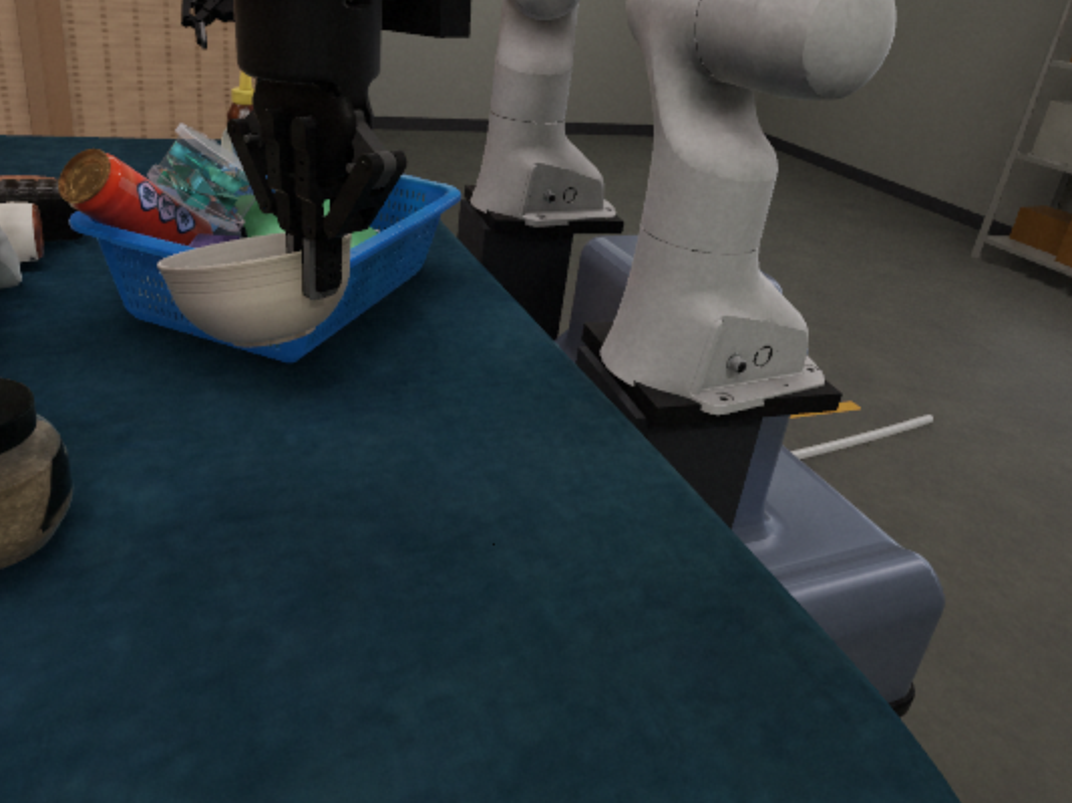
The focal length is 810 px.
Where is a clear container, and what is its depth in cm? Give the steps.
Location: (177, 164)
Edges: (188, 209), (219, 165)
Size in the image = √((219 - 188)² + (209 - 165)²) = 54 px
Physical size ≈ 5.0 cm
Distance from the camera = focal length · physical size / size in the image = 810 · 5.0 / 54 = 75.0 cm
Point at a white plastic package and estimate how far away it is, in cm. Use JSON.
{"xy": [7, 264], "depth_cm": 80.5}
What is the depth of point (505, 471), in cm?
63.5
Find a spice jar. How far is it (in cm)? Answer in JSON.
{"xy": [27, 484], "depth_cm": 47.0}
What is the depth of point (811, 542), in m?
1.159
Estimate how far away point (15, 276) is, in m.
0.818
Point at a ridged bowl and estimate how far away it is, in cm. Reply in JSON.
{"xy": [244, 298], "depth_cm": 46.0}
